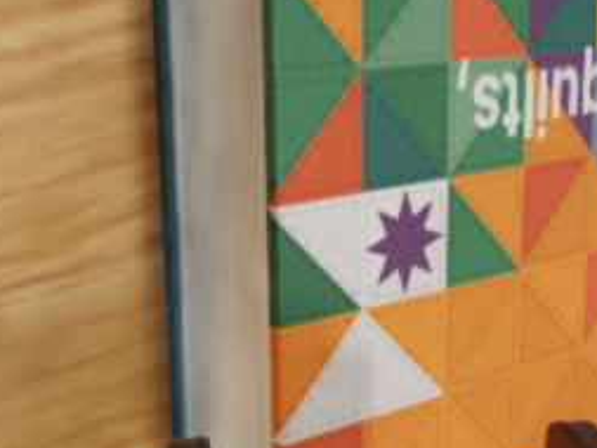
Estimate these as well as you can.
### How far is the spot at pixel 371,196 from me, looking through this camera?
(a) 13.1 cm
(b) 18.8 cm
b

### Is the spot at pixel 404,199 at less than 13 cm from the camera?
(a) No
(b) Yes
a

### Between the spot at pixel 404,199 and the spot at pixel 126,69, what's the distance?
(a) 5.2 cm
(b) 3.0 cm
a

